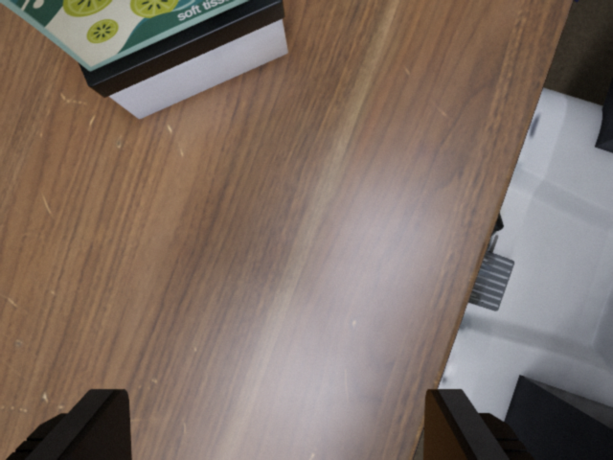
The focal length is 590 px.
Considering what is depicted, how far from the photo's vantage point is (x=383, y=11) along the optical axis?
1.299ft

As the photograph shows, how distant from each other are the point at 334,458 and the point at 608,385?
0.655 meters

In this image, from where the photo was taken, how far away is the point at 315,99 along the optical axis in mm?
394

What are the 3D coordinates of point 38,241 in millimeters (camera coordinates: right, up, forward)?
(-180, -7, 395)

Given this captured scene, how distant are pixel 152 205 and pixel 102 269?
0.054 meters

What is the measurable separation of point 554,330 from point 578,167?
0.251 meters

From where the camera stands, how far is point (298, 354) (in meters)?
0.386

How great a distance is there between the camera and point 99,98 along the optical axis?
399mm

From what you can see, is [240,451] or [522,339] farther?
[522,339]

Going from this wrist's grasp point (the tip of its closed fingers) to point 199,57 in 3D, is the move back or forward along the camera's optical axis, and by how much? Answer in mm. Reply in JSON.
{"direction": "forward", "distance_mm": 218}

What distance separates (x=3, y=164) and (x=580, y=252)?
2.673 ft

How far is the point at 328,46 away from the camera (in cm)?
39.6

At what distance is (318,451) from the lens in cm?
38.2

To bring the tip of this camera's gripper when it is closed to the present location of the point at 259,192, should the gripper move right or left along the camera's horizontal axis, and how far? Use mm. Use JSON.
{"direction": "left", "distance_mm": 25}

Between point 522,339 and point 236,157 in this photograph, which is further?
point 522,339

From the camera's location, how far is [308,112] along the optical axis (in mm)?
394

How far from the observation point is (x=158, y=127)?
39.7 cm

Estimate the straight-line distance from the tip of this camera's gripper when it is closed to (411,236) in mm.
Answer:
277

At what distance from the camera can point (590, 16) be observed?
127.4 centimetres

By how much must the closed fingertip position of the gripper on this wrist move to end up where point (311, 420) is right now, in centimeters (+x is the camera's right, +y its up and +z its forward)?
(1.0, -8.1, 26.0)

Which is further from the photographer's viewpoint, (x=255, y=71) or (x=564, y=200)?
(x=564, y=200)

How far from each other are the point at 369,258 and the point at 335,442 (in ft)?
0.398

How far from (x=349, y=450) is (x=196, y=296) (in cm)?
14.1

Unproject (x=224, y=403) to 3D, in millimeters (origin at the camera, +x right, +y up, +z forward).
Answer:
(-54, -114, 386)

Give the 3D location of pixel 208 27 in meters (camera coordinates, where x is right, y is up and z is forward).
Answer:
(-0.052, 0.108, 0.315)
